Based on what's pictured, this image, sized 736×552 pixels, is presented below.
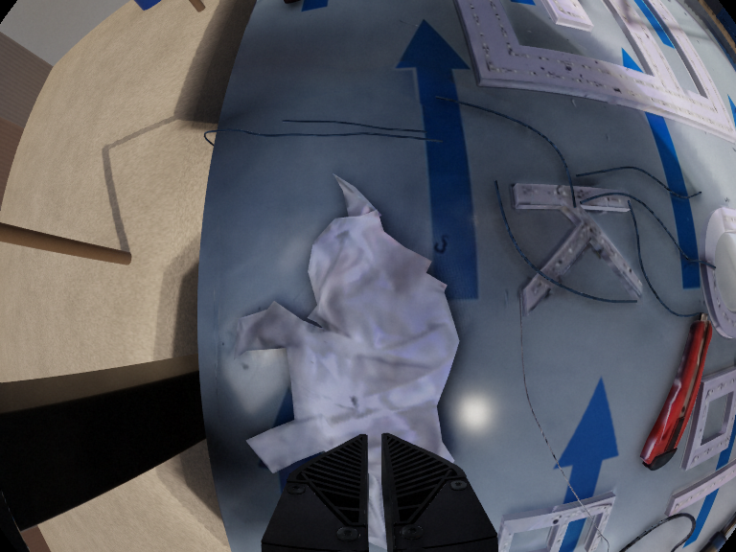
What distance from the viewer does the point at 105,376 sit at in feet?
1.25

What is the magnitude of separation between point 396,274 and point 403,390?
73mm

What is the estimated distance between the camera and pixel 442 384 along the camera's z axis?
188mm

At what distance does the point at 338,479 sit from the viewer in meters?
0.08

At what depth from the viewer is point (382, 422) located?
0.584 feet

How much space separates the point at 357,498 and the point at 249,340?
0.553ft

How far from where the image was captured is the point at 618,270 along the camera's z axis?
0.578 feet

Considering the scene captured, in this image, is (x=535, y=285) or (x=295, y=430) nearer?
(x=535, y=285)

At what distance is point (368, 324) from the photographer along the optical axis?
18.7 cm

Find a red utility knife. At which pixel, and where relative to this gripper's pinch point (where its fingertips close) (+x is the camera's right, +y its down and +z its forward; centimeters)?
[673,427], offset (26.1, 5.1, 2.9)

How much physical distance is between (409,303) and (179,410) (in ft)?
1.64

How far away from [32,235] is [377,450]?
1.61 metres

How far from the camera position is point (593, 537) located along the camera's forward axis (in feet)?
0.49

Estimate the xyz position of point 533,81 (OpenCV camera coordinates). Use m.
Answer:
(0.138, -0.163, 0.196)

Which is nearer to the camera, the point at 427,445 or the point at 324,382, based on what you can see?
the point at 427,445

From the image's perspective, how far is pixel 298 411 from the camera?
0.21 m

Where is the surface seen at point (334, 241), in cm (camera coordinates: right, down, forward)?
(-2.3, -2.4, 21.1)

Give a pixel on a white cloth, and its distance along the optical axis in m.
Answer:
[381, 295], 0.186 m

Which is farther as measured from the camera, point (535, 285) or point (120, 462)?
point (120, 462)
